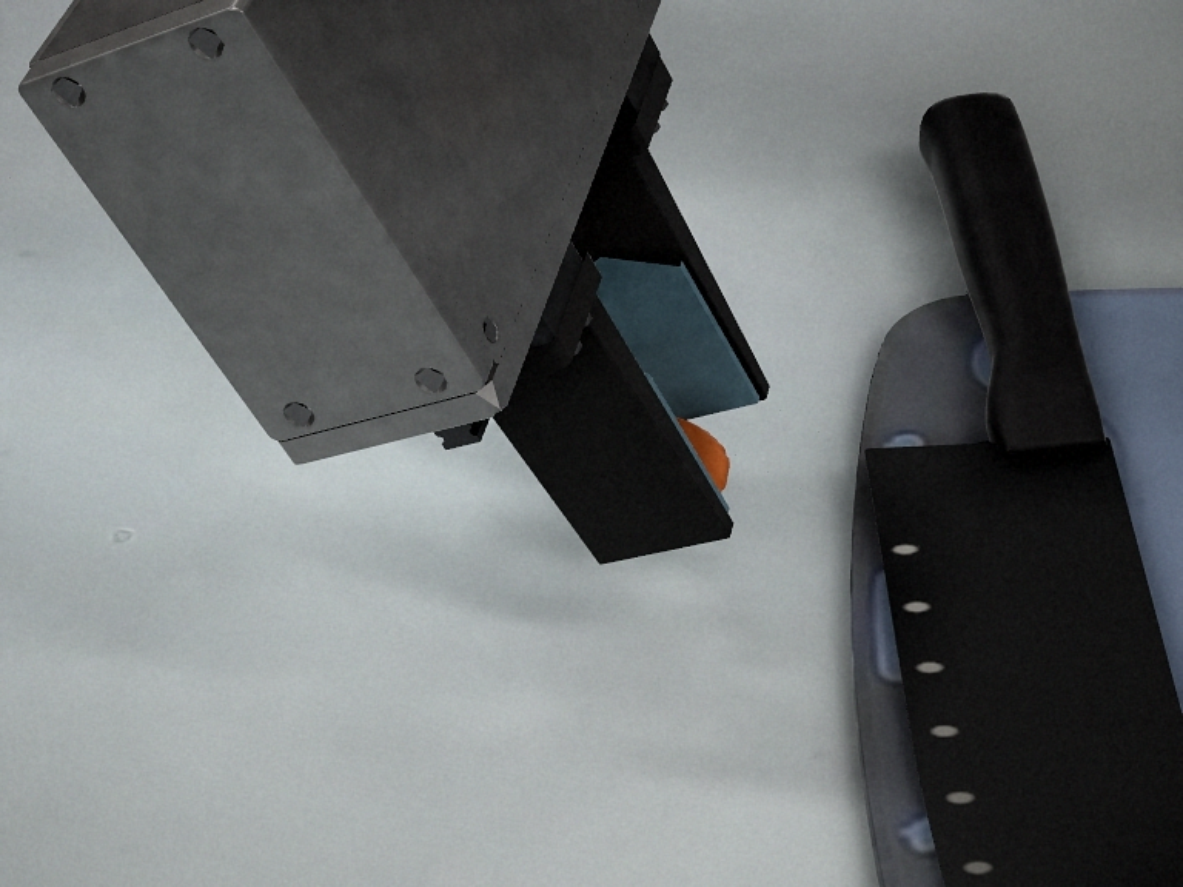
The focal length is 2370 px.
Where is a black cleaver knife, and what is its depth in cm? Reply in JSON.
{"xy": [968, 533], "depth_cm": 52.0}
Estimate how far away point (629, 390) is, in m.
0.446
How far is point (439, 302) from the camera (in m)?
0.377
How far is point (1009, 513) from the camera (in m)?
0.524
